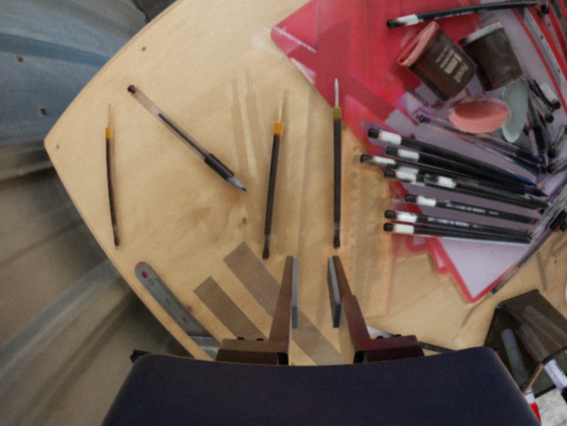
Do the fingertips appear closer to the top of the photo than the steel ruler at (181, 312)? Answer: yes
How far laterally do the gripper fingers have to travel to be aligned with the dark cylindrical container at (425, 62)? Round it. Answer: 7 cm right
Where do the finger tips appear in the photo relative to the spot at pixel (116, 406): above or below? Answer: above
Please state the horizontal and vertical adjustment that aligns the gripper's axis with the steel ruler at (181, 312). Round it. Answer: 12 cm left, 8 cm down
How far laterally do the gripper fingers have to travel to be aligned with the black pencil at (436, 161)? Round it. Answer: 9 cm right
